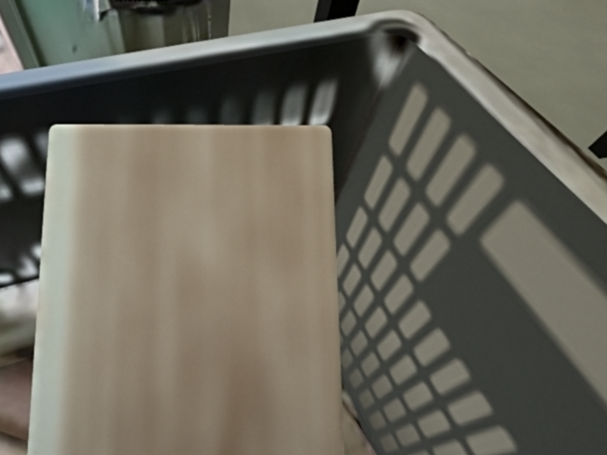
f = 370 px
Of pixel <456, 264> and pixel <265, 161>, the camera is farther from pixel <456, 264>.
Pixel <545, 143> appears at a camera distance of 186 mm.
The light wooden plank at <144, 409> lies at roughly 50 mm from the camera.
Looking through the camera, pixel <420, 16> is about 233 mm away.
